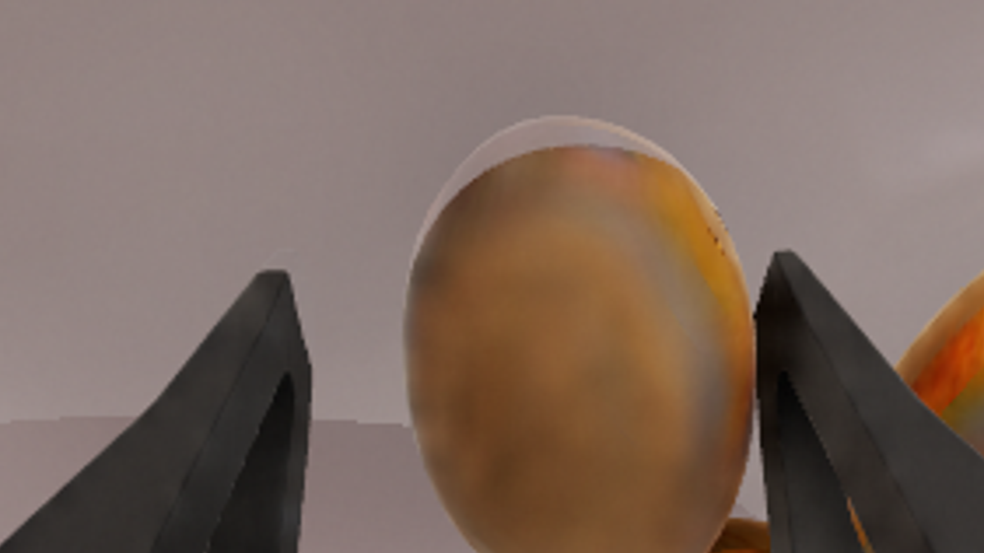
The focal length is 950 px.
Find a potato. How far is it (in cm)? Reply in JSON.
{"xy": [642, 372], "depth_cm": 9.7}
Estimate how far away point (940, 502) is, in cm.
7.2
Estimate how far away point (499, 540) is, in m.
0.11
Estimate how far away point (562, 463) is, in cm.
10.1
